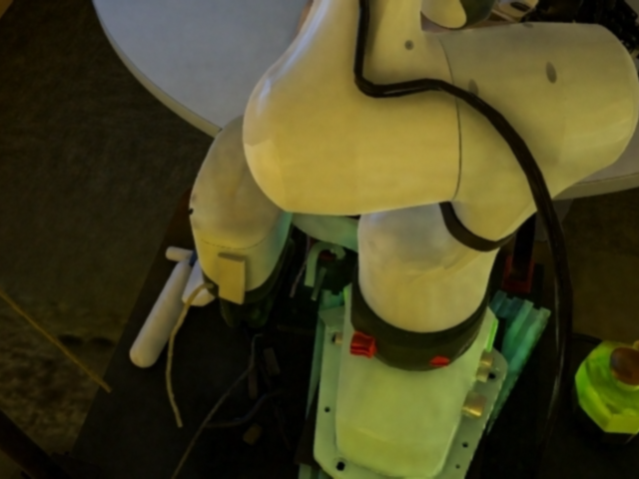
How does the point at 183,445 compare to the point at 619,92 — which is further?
the point at 183,445

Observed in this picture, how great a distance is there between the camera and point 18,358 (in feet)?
5.459

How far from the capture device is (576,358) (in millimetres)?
790

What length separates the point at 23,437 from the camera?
24.50 inches

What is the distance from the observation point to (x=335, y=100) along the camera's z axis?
0.431m

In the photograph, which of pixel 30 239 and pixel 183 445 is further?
pixel 30 239

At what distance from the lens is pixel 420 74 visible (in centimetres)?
43.2

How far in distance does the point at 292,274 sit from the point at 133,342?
0.642ft

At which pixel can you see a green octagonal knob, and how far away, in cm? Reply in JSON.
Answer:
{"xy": [615, 374], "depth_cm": 69.0}

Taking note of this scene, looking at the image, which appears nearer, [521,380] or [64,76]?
[521,380]

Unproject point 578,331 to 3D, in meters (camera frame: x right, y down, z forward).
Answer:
(0.283, 0.101, 0.809)

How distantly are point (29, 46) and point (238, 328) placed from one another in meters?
1.827

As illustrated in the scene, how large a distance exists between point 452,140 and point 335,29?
0.095 meters

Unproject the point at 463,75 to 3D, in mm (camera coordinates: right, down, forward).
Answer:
(85, -97, 435)

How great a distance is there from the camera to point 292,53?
454 mm

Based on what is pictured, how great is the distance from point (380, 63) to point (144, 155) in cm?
166.7

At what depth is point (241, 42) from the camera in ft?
3.774

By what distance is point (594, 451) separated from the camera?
28.81 inches
